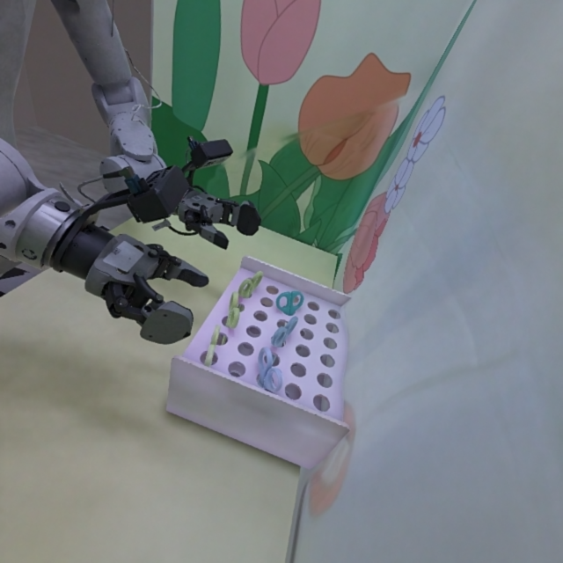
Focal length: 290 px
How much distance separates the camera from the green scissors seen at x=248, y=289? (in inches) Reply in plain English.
It's 21.1 in away.

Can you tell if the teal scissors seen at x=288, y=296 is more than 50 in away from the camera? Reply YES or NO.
NO.

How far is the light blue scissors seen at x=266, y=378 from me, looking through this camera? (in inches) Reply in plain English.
Around 16.3 in.

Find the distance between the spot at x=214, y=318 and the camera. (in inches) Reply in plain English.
19.2 in or so.

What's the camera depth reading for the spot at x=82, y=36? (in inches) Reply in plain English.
Roughly 22.2 in from the viewpoint.

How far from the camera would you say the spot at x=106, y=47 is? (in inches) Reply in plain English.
The spot at x=106, y=47 sits about 23.4 in away.

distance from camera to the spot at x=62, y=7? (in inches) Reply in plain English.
Maybe 20.9 in.

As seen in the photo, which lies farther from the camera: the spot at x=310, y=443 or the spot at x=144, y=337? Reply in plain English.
The spot at x=310, y=443 is further.

